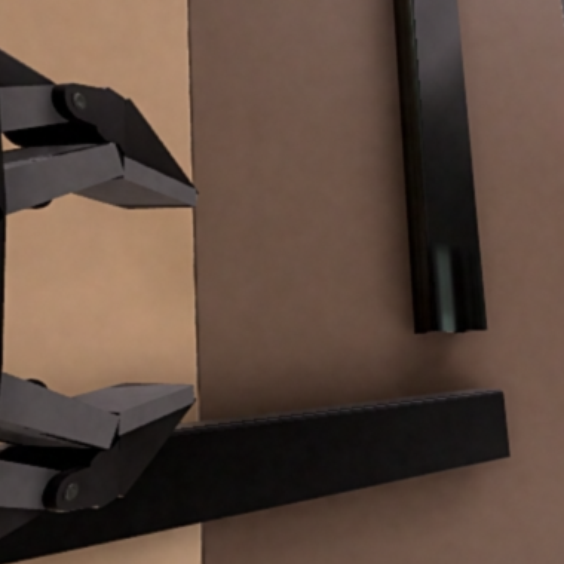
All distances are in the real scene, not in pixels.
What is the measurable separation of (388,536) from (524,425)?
114 millimetres

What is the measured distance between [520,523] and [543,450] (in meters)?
0.048

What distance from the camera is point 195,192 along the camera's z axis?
16.3cm

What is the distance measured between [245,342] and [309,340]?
3.3 cm

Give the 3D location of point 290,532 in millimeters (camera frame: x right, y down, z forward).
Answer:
(9, 123, 219)

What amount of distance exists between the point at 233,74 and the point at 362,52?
8.8 centimetres

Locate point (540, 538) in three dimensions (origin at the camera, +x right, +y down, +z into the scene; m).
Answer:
(0.168, 0.164, 0.247)

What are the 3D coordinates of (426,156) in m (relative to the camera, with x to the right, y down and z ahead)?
(0.091, -0.075, 0.248)

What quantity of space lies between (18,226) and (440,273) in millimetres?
201

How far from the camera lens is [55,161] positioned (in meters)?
0.110

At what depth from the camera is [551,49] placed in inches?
12.83

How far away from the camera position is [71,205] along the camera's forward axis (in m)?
0.227

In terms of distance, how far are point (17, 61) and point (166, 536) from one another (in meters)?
0.188

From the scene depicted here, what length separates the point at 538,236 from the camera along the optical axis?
0.945 ft

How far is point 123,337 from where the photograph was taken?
0.221 metres

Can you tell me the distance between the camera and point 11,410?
0.326 ft

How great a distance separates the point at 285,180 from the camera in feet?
0.826

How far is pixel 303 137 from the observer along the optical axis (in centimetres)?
25.9
